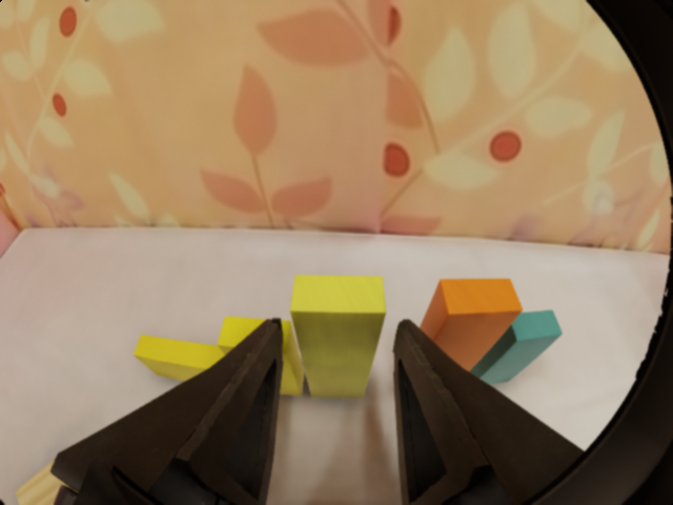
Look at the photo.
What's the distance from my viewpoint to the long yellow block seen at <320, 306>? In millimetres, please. 84 mm
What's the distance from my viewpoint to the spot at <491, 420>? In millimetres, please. 41 mm
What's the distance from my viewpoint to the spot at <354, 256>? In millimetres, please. 224 mm
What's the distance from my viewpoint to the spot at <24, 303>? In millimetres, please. 173 mm
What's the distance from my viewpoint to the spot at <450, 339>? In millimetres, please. 93 mm
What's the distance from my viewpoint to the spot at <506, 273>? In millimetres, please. 210 mm
